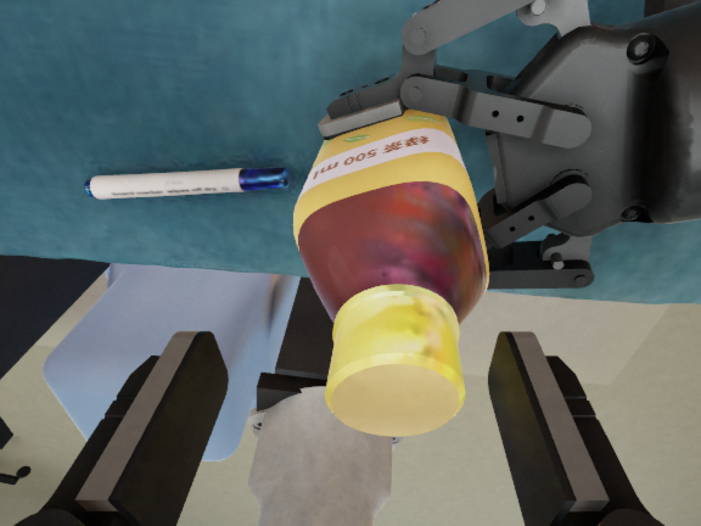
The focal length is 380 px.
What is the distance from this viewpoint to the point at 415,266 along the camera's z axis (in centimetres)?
9.7

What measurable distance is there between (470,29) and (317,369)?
0.381 metres

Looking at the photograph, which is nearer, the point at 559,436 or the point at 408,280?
the point at 559,436

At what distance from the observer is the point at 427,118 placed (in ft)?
0.459

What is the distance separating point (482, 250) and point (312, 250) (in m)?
0.053

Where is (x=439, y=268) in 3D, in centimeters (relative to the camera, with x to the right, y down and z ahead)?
(2.4, 0.1, 9.9)

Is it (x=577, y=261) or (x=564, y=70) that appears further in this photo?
(x=577, y=261)

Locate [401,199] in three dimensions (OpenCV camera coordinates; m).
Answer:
(0.014, -0.018, 0.105)

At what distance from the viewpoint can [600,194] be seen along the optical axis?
0.146 m

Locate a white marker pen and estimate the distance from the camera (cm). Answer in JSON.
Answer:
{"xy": [116, 185], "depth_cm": 28.9}

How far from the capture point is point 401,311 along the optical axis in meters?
0.086

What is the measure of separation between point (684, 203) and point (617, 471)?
0.102 metres

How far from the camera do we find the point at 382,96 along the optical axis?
5.92 inches

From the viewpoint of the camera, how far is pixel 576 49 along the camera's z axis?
120 millimetres

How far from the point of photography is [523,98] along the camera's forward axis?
131 mm

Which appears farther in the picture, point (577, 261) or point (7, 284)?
point (7, 284)

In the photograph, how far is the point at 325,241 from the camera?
109mm

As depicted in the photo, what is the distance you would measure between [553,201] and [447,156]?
61 mm
